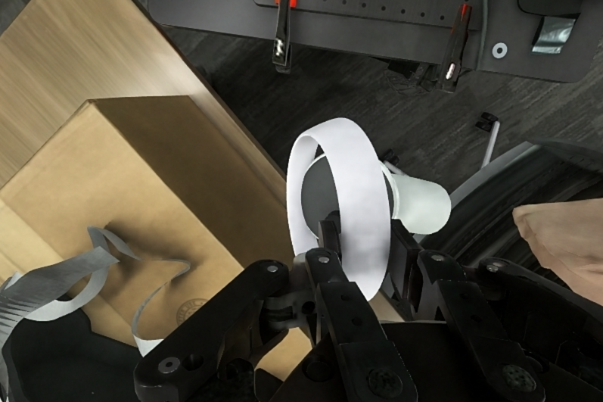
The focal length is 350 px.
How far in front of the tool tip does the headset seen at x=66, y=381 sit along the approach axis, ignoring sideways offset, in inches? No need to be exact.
5 in.
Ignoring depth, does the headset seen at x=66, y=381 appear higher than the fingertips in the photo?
No.
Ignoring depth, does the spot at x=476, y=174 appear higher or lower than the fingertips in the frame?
Higher.
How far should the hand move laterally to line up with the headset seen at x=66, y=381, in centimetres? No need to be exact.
Left 26 cm.
